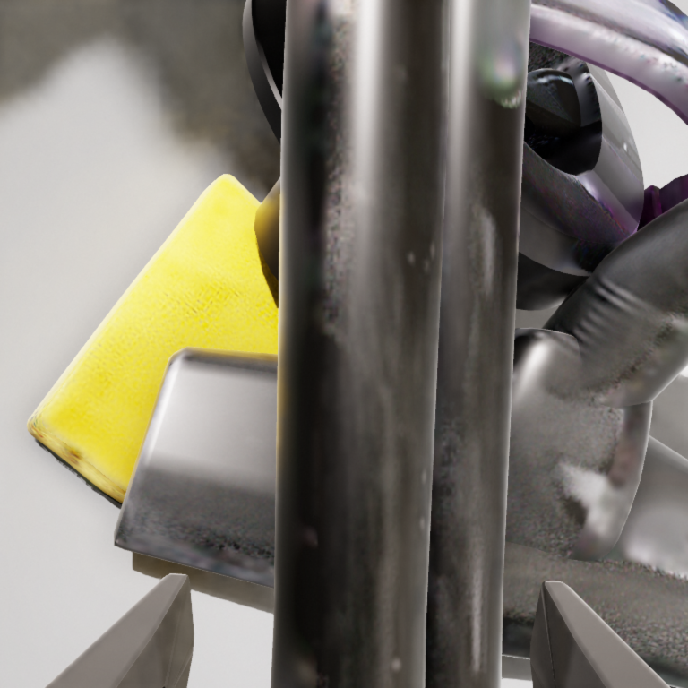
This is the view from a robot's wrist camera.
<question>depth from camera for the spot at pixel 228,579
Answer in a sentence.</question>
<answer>The range from the camera to the spot at pixel 228,579 is 26.6 centimetres.</answer>
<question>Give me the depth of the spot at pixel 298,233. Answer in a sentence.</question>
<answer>From where the picture was taken, the spot at pixel 298,233 is about 15.1 centimetres away.</answer>
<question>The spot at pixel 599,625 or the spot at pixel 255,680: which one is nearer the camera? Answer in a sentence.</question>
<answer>Between the spot at pixel 255,680 and the spot at pixel 599,625, the nearer to the camera turns out to be the spot at pixel 599,625.</answer>
